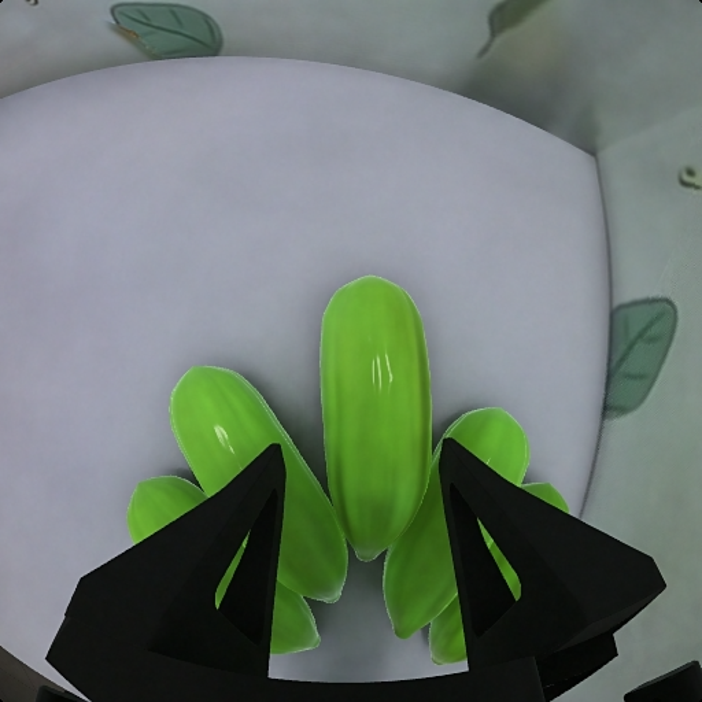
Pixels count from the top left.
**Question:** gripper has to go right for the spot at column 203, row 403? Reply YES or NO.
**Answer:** NO

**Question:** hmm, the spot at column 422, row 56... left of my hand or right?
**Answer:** Right

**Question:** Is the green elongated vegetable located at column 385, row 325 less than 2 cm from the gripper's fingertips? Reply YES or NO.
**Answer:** NO

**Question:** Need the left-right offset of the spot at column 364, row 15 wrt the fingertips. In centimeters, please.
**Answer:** Right 0.6 cm

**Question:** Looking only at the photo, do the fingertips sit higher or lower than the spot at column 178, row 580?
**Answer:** Higher

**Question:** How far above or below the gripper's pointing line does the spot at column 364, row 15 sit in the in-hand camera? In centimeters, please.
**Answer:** Up 21.1 cm

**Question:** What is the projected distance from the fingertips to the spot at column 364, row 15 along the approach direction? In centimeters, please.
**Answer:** Approximately 15.6 cm

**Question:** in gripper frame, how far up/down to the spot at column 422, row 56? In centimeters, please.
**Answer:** Up 19.1 cm

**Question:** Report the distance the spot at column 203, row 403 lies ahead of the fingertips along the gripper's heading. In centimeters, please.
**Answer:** Approximately 1.9 cm

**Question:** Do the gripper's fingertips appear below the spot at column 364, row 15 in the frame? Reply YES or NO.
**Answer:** YES

